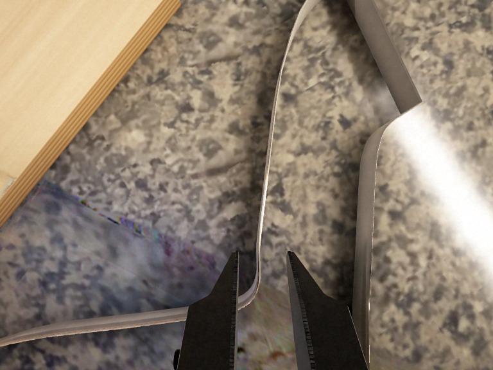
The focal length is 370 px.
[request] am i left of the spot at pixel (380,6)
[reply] yes
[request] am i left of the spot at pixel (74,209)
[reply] no
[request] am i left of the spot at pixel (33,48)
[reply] no
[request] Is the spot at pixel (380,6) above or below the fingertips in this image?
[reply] above
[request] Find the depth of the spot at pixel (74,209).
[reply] 0.161 m
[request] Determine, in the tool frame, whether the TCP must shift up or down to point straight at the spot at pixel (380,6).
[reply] up
